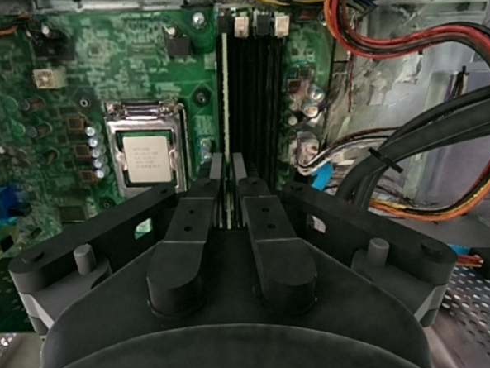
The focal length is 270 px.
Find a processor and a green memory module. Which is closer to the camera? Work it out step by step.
Processor: pixel (146, 147), depth ≈ 17.8 cm
Green memory module: pixel (225, 53), depth ≈ 12.4 cm
Depths: 12.4 < 17.8
Closer: green memory module
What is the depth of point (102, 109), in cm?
17.5
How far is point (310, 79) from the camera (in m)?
0.164
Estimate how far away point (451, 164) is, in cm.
19.8
